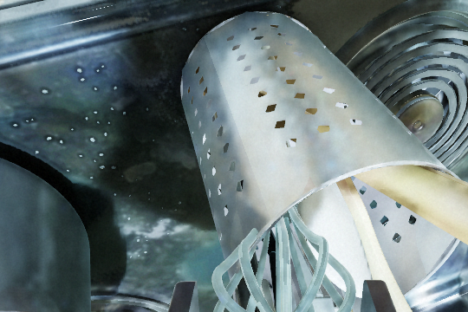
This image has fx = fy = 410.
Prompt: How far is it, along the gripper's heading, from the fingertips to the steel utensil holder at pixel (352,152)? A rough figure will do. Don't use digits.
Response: Three centimetres.

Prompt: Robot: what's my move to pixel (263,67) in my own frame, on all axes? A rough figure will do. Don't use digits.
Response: Left: one centimetre, up: six centimetres, forward: eleven centimetres.

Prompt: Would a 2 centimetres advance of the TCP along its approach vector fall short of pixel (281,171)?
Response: Yes.

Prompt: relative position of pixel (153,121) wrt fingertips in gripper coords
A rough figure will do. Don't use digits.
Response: Left: nine centimetres, up: one centimetre, forward: nineteen centimetres.

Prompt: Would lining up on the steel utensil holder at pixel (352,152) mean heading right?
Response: Yes.

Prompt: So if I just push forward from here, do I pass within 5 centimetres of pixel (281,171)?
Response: Yes.

